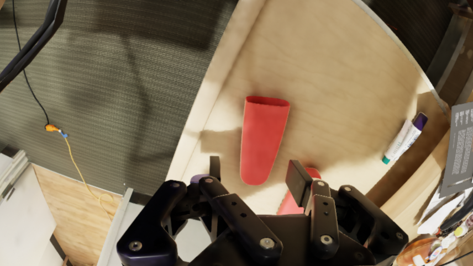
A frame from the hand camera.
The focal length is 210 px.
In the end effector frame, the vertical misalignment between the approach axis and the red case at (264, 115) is 1.4 in up.
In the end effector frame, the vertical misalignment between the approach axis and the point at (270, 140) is 0.4 in up.
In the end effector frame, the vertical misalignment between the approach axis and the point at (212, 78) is 2.7 in up.
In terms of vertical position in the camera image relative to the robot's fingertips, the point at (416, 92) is further up.
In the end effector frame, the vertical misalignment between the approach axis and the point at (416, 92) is 3.3 in up.
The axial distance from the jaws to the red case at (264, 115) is 1.2 in.
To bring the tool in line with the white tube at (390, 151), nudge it right.
